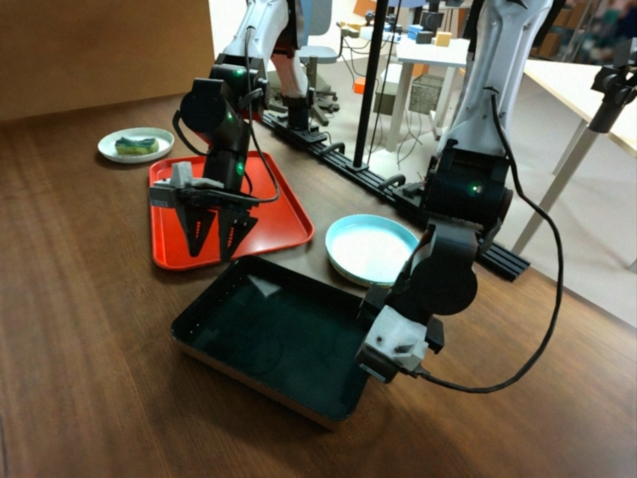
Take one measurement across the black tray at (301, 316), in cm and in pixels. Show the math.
Actual size ≈ 18.5 cm
Edges: (252, 388), (311, 277)
Size in pixels = √((311 − 252)² + (388 − 277)²) = 126 px
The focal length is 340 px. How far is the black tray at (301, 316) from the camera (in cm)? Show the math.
Distance = focal length × actual size / size in pixels = 340 × 18.5 / 126 = 49.9 cm
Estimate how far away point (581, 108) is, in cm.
147.6
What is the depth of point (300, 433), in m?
0.413
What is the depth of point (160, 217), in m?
0.710
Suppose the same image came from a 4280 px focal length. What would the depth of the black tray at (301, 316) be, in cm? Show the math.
Distance = focal length × actual size / size in pixels = 4280 × 18.5 / 126 = 628.4 cm
